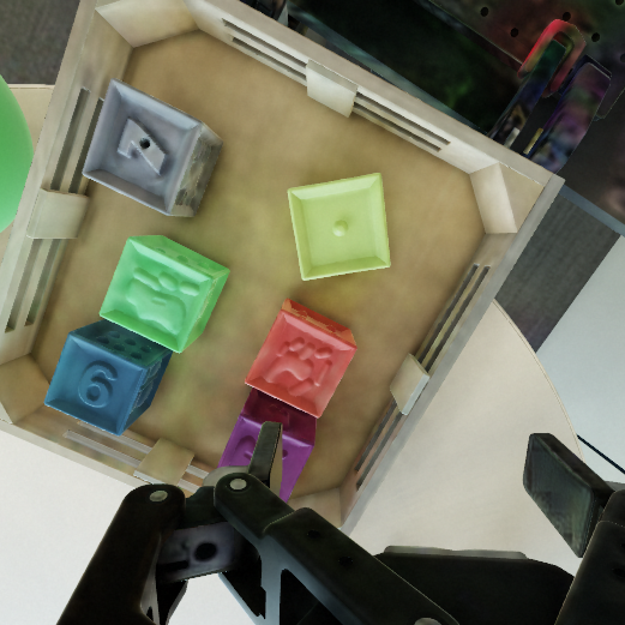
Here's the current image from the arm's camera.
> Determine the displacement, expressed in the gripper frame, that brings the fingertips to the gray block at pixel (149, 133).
left by 128 millimetres, up by 130 millimetres, forward by 108 millimetres
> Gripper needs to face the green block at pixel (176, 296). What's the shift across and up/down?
left by 120 millimetres, up by 38 millimetres
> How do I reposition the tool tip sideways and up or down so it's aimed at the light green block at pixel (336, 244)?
left by 22 millimetres, up by 69 millimetres
